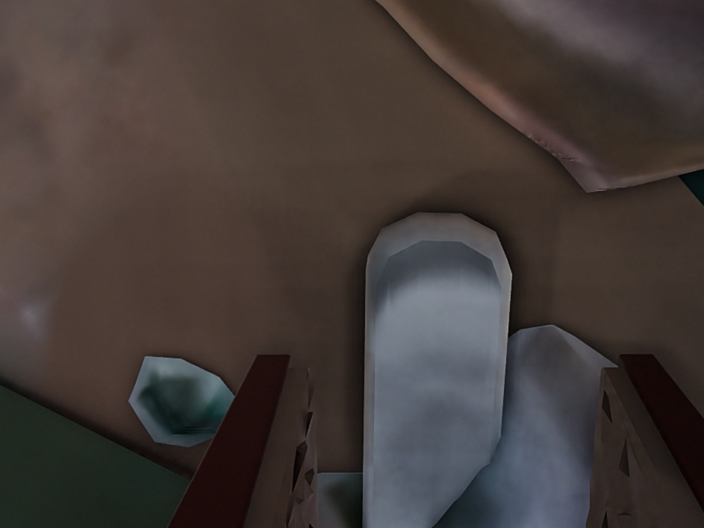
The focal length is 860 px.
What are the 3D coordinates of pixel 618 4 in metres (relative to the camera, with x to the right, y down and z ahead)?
(0.020, -0.020, 0.064)

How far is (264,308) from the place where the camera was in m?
0.121

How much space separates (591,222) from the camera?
0.114 meters

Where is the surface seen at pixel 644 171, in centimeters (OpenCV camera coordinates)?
(3.6, -1.1, 10.3)

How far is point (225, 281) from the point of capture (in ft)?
0.395

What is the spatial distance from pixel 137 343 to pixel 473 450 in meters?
0.050

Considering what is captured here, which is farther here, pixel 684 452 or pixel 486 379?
pixel 486 379

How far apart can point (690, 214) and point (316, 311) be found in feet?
0.174

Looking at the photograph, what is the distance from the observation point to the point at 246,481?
6.5 centimetres

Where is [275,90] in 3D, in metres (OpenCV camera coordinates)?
(-0.010, -0.022, 0.111)

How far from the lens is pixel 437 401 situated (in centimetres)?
11.5

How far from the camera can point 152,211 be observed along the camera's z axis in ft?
0.387

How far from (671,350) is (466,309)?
0.033 m

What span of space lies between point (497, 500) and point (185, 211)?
58 millimetres

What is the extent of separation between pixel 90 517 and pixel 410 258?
0.178 feet

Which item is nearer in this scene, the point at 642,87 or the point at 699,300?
the point at 642,87

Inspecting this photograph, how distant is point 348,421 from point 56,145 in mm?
56

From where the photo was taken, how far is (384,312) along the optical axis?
0.111 meters

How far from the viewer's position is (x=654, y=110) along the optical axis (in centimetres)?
7.8

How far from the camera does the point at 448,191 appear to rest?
0.114m

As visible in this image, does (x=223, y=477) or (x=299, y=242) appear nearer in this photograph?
(x=223, y=477)
